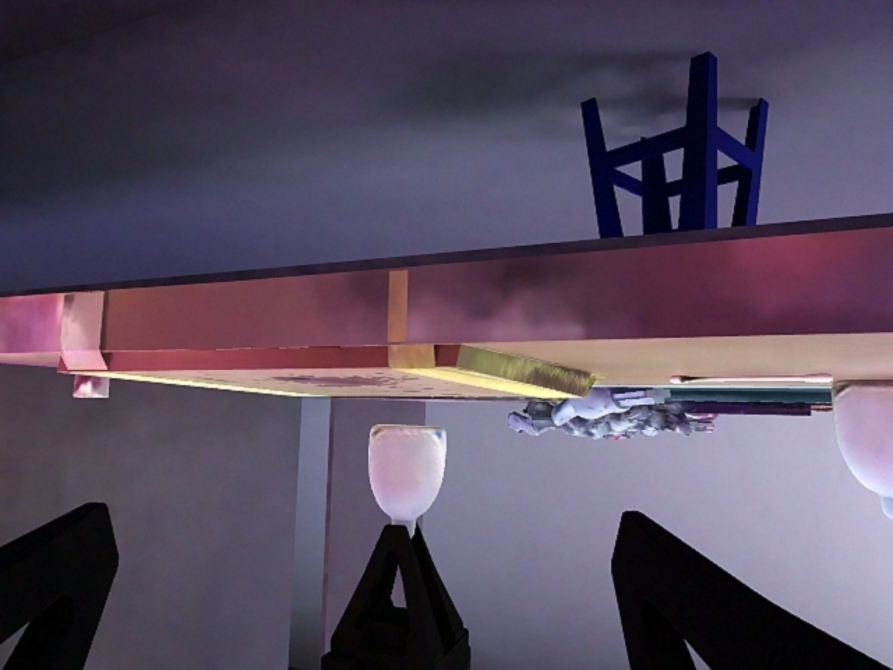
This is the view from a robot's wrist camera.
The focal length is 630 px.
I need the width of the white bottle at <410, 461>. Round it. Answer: 5 cm
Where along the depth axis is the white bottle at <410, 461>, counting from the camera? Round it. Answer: 39 cm
